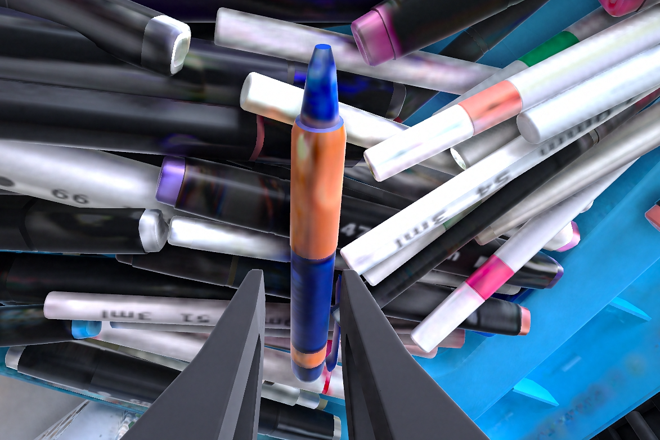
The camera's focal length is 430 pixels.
Query: How far away from the fingertips is the white marker at 516,155? Reply in plain English.
Result: Around 6.6 cm, I'd say.
Query: Does the end effector need a leftward or rightward shift to align with the spot at 173,43? Reply in plain English.
Result: Left.
Query: The spot at 654,200, left or right of the fingertips, and how much? Reply in plain English.
Result: That's 12.5 cm right.
Query: If you want to line up with the spot at 468,124, is it a left or a right move? Reply in plain English.
Result: Hmm, right.
Query: How far does the TCP still need to travel forward to reach the level of the spot at 654,200? Reply in plain English.
Result: Estimated 4.9 cm.
Query: Is the gripper going to be short of the spot at 468,124 even after moving 1.1 cm in the direction it points?
Result: yes
